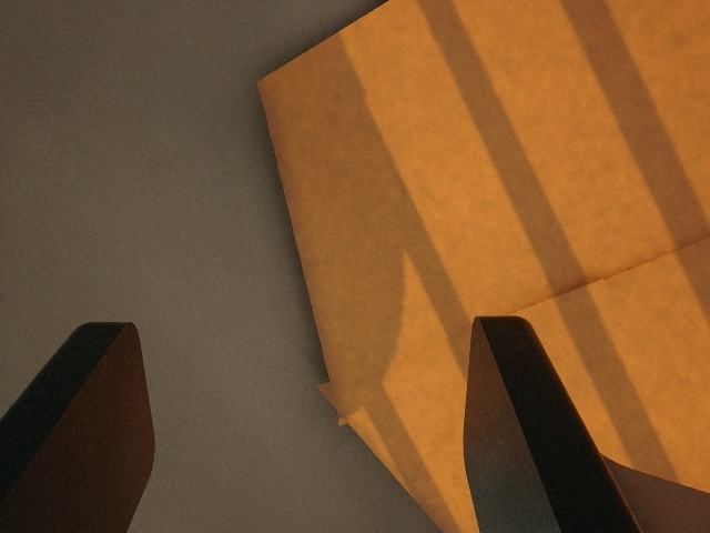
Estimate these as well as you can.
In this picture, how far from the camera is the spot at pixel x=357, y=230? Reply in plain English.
It's 0.148 m away.

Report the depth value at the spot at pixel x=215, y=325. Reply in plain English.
The camera is 0.179 m from the spot at pixel x=215, y=325.

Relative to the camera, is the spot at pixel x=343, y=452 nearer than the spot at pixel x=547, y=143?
no

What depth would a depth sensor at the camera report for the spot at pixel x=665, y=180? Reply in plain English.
It's 0.128 m away.

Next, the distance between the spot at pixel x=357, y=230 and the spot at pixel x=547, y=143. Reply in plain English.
It's about 0.046 m.

